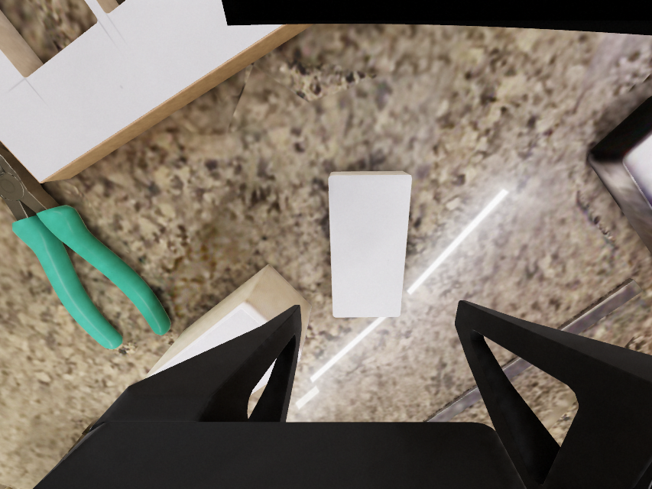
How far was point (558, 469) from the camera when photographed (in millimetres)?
62

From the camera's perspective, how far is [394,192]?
15.0cm

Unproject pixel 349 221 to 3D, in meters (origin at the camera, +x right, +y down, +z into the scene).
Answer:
(0.017, -0.015, 0.159)

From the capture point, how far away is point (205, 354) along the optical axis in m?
0.068

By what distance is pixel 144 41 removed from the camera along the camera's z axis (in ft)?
0.439

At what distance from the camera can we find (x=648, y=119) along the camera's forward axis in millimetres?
126

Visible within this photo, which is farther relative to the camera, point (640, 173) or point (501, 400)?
point (640, 173)

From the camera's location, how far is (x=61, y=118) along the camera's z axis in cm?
15.1

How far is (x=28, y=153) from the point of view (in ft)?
0.527

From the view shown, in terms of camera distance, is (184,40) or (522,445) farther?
(184,40)

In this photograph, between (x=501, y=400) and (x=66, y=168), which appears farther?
(x=66, y=168)

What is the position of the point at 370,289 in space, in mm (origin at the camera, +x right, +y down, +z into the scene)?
(33, 32, 176)

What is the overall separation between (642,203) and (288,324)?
0.710 ft

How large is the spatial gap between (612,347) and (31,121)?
265 millimetres

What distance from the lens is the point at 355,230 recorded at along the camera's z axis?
0.528 ft

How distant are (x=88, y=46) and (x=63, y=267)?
0.482 ft

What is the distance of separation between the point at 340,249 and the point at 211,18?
0.134m
